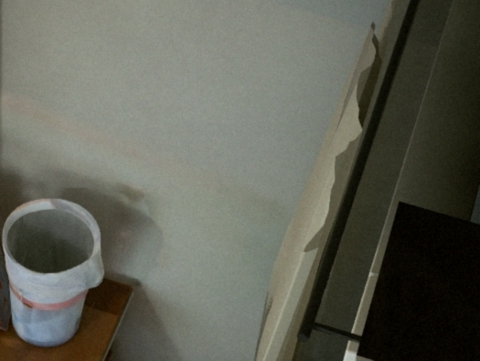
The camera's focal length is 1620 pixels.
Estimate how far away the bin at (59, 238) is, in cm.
410.0
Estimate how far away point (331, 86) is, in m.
3.514
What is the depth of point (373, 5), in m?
3.327
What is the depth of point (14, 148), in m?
3.960
